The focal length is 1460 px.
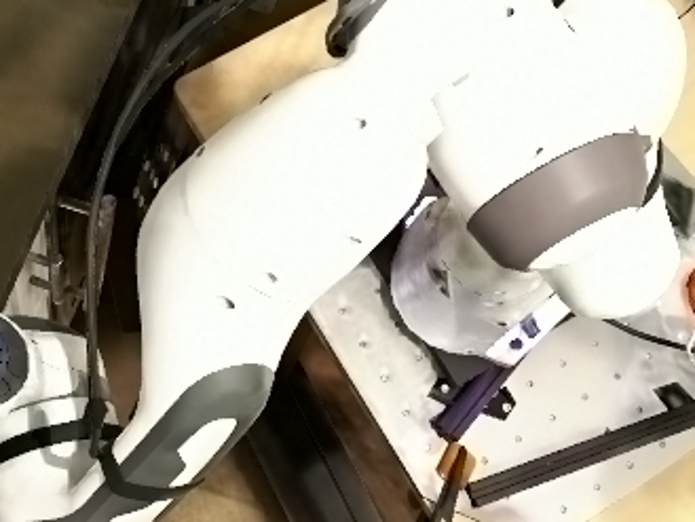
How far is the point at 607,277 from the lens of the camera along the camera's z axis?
1074mm

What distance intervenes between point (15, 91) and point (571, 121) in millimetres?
705

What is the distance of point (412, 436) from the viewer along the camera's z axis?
1.439 m

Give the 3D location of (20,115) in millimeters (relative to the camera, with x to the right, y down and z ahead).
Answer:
(-298, -132, 1323)

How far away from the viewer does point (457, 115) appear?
78.0 cm

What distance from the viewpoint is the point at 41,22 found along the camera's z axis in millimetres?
1354

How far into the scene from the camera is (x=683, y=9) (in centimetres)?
164.8

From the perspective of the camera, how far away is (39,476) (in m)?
0.934

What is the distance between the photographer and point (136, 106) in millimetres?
826

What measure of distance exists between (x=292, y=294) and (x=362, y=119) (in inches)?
4.36

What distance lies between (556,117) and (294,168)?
0.463 feet

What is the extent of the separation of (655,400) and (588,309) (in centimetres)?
42.3

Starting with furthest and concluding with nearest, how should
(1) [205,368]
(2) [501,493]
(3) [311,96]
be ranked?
(2) [501,493]
(1) [205,368]
(3) [311,96]

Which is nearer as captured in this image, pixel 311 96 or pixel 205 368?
pixel 311 96

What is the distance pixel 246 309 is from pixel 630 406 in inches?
29.78

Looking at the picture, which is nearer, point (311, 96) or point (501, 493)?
point (311, 96)

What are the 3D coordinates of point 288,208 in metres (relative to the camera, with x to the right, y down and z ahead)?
(-0.031, -0.028, 0.766)

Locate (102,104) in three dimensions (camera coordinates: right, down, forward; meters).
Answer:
(-0.280, -0.178, 1.660)

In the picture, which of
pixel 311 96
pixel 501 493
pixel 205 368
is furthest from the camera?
pixel 501 493

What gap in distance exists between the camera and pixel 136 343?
7.251 feet

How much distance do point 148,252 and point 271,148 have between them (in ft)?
0.379

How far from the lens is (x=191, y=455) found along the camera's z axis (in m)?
0.872
